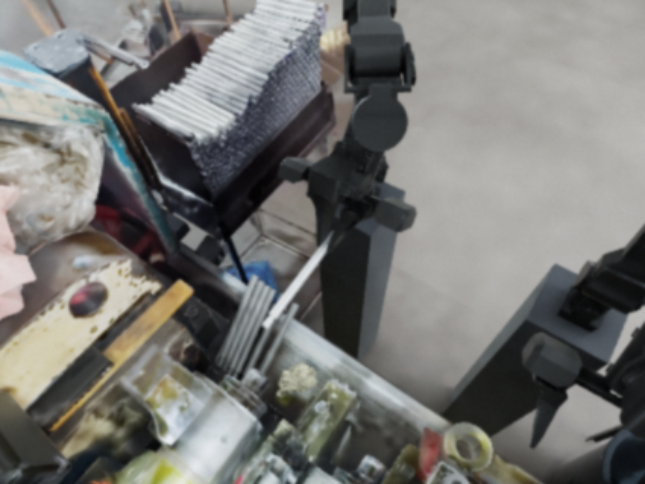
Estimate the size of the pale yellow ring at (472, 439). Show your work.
Physical span ~ 6.6 cm
Edge pixels: (450, 465), (483, 431)
Apparent span = sqrt((483 - 450)**2 + (465 - 431)**2) = 47 px
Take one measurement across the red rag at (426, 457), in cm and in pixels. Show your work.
Physical span ~ 6.2 cm
Edge pixels: (424, 474), (432, 429)
Apparent span = sqrt((432 - 424)**2 + (474 - 429)**2) = 46 px
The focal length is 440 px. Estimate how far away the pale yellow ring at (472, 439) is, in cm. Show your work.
Distance from the camera = focal length * physical span / apparent span = 440 * 6.6 / 47 = 61.8 cm
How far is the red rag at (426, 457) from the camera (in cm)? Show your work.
Distance from the camera = focal length * physical span / apparent span = 440 * 6.2 / 46 = 59.3 cm
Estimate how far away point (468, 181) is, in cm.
204.1
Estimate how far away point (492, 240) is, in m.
1.865
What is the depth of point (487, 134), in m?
2.189
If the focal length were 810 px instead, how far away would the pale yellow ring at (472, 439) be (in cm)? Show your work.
Distance from the camera = focal length * physical span / apparent span = 810 * 6.6 / 47 = 113.7 cm
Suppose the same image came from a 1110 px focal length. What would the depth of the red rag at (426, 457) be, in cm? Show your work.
Distance from the camera = focal length * physical span / apparent span = 1110 * 6.2 / 46 = 149.6 cm
